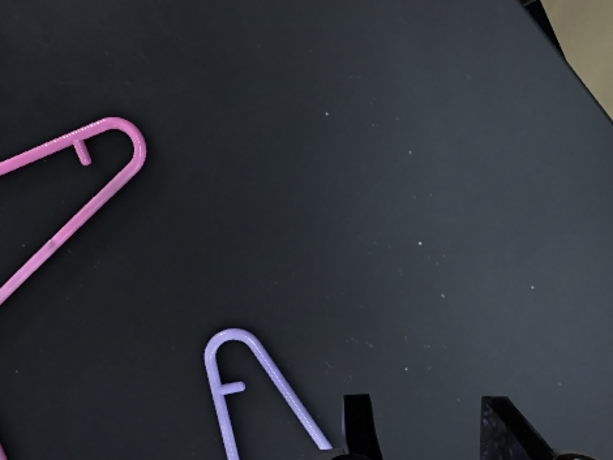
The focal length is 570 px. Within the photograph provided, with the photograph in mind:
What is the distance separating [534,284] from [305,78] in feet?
0.622

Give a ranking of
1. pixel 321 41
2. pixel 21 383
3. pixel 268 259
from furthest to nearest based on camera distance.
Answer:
pixel 21 383 > pixel 268 259 > pixel 321 41

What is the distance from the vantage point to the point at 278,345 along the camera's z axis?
0.365 metres

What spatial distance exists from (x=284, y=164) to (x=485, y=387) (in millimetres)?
191

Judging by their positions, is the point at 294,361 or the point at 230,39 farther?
the point at 294,361

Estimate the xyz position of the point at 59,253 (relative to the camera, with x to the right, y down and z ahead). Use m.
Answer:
(-0.154, 0.015, 0.366)

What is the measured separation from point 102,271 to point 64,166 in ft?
0.227

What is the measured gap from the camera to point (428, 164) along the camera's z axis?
0.342 m

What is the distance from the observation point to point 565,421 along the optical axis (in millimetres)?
359

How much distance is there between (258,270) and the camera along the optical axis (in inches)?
14.12

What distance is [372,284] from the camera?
1.165 ft

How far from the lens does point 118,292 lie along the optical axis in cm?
36.7

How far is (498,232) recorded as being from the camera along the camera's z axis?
0.344 m

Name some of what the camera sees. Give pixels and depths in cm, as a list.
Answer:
- purple coat hanger [256,344]: 36.0 cm

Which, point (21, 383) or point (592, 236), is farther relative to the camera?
point (21, 383)

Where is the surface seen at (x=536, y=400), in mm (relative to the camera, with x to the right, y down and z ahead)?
(148, 110, 359)

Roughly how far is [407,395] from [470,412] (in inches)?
1.65

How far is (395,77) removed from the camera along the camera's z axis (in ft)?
1.100
